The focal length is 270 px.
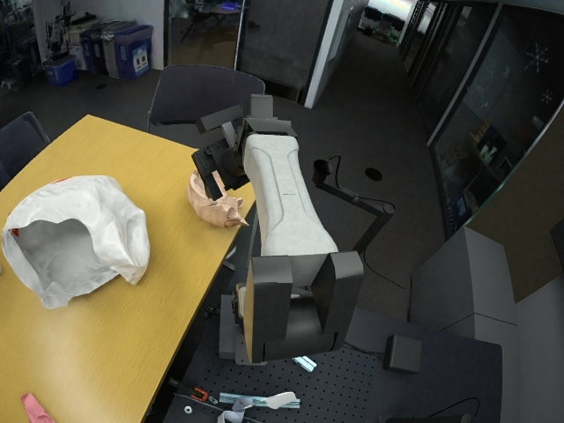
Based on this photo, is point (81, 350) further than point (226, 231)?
No

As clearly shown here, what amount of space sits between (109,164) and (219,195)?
1.896 feet

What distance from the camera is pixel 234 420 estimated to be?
0.487 meters

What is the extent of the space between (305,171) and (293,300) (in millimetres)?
2303

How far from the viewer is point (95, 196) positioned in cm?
47.8

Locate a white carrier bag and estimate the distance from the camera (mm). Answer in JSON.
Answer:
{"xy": [49, 223], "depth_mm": 567}

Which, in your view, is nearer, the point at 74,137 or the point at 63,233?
the point at 63,233

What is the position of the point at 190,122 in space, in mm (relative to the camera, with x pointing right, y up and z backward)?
(-421, 408, -1141)

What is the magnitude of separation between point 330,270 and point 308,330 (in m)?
0.063

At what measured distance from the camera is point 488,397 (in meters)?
0.599

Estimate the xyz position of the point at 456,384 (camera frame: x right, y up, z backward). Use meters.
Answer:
(0.590, -0.587, -0.638)

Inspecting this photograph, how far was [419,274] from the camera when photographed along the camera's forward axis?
5.830ft

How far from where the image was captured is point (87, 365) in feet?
1.373

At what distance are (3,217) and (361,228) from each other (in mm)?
2298

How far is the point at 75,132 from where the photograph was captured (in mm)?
867

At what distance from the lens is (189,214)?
0.735m

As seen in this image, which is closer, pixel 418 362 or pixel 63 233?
pixel 63 233

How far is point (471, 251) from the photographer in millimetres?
1292
